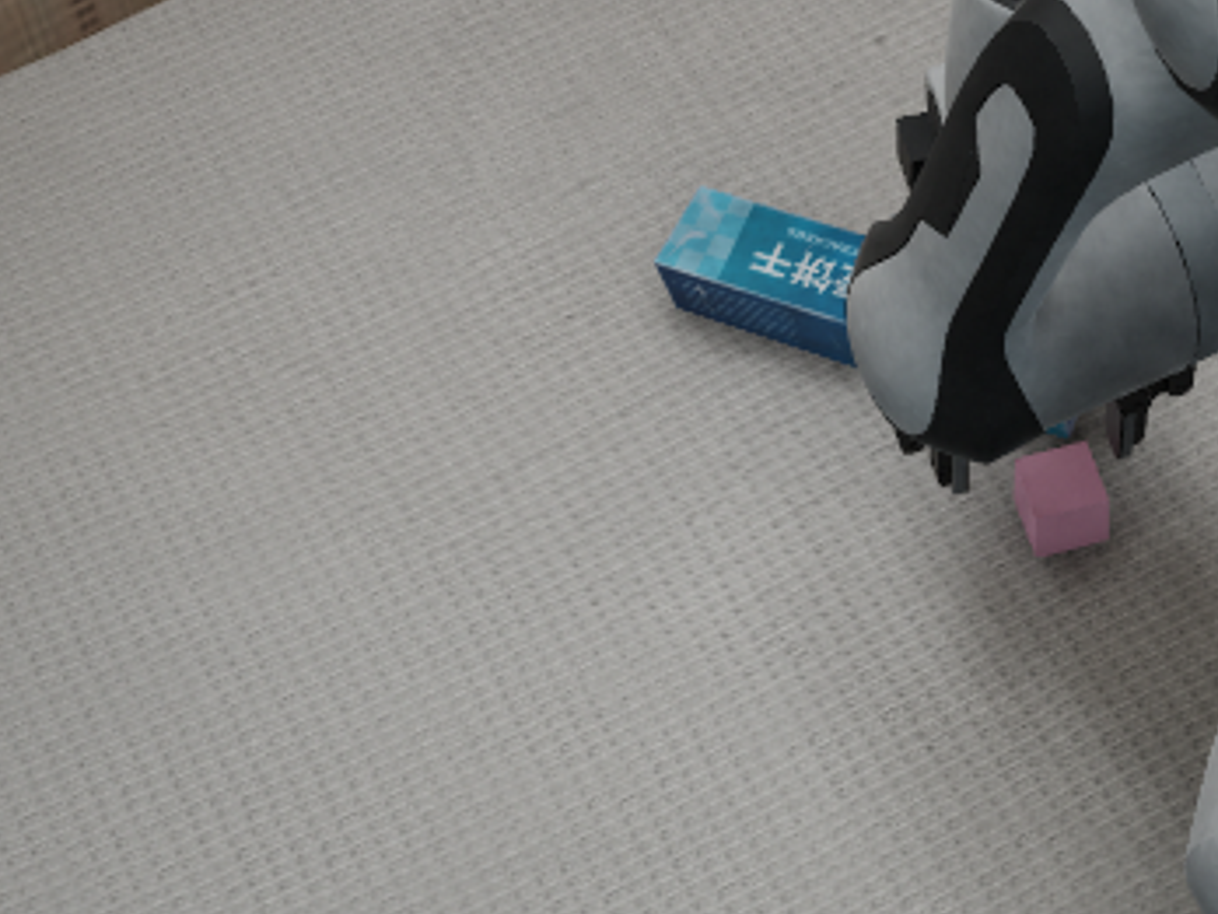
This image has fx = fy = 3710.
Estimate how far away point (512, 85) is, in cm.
190.8
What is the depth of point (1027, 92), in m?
1.230
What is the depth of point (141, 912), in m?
1.669
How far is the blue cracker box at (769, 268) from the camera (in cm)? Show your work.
Physical span ~ 6.1 cm
Opposite edges: (749, 332), (788, 213)
Apparent span = sqrt((788 - 749)**2 + (332 - 213)**2) = 125 px
Depth = focal length * physical span / apparent span = 3710 * 6.1 / 125 = 181.0 cm
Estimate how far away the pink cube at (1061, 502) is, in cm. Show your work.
Physical span ~ 4.7 cm
Opposite edges: (1049, 452), (1073, 549)
Apparent span = sqrt((1073 - 1049)**2 + (549 - 452)**2) = 100 px
Depth = focal length * physical span / apparent span = 3710 * 4.7 / 100 = 174.4 cm
